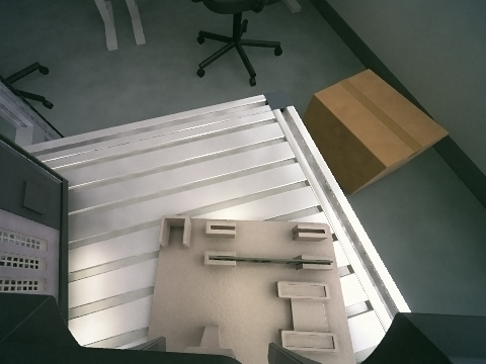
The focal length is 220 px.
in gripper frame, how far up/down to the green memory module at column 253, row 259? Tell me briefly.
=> Move 0.013 m down.
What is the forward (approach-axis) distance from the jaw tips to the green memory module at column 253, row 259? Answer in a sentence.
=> In the pointing direction, the distance still to close between the jaws and the green memory module at column 253, row 259 is 0.112 m.
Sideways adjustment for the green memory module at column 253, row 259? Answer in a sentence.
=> The side offset from the fingertips to the green memory module at column 253, row 259 works out to 0.038 m to the right.
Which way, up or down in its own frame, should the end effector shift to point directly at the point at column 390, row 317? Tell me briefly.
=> Move down.
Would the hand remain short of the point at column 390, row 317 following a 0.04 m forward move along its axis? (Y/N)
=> Y
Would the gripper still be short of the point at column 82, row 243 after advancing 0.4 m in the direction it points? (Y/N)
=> N
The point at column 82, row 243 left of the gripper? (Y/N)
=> Y
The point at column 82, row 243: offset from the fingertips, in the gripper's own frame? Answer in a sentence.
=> The gripper should go 0.183 m to the left, 0.024 m down and 0.156 m forward.
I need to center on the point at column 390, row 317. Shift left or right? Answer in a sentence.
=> To reach the point at column 390, row 317, the hand has to go right.
